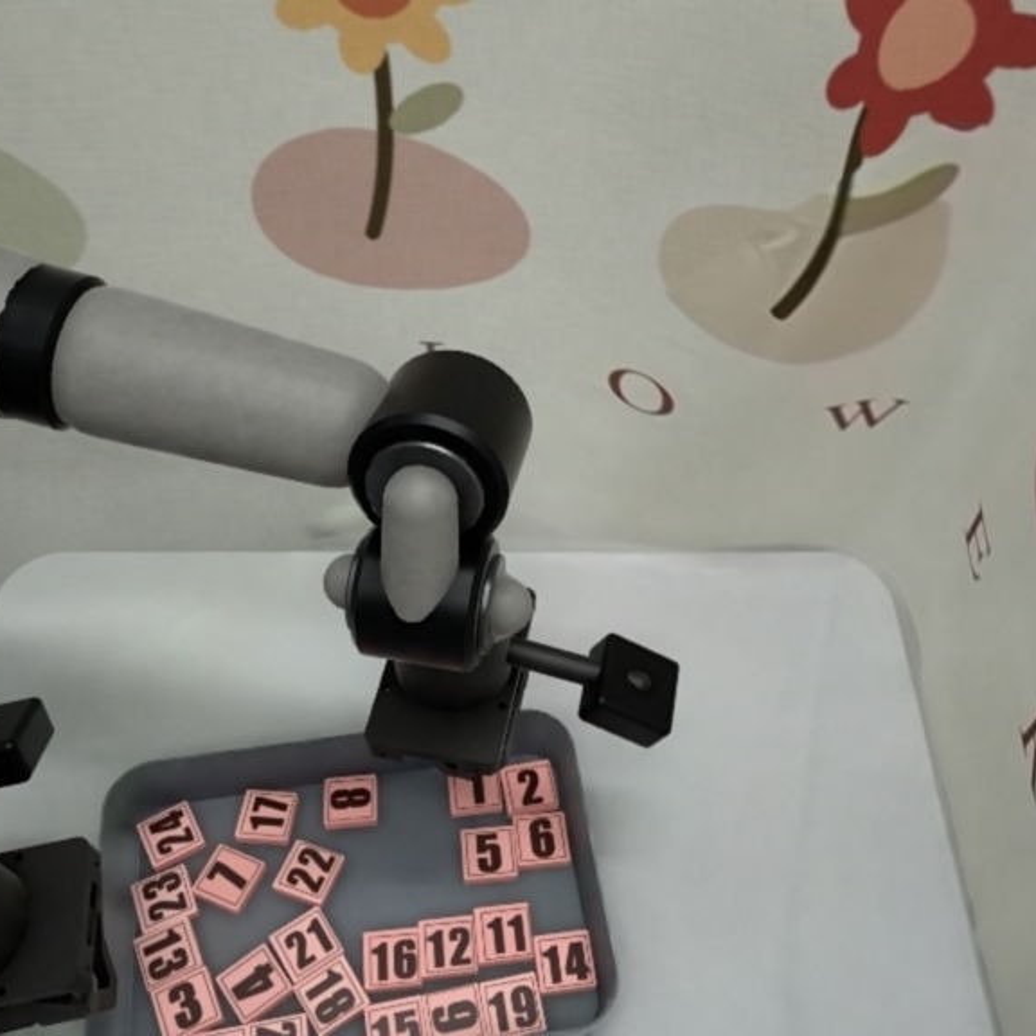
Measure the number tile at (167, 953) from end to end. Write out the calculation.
Physical span ≈ 3.0 cm
Opposite edges: (157, 930), (179, 978)
Span in pixels = sqrt((179 - 157)^2 + (978 - 930)^2) = 53 px
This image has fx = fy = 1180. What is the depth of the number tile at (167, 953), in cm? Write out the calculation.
Distance = focal length * physical span / span in pixels = 1180 * 3.0 / 53 = 66.8 cm
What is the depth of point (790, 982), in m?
0.64
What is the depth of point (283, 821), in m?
0.68
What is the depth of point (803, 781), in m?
0.72
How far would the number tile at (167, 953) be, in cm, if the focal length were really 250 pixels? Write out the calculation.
Distance = focal length * physical span / span in pixels = 250 * 3.0 / 53 = 14.2 cm
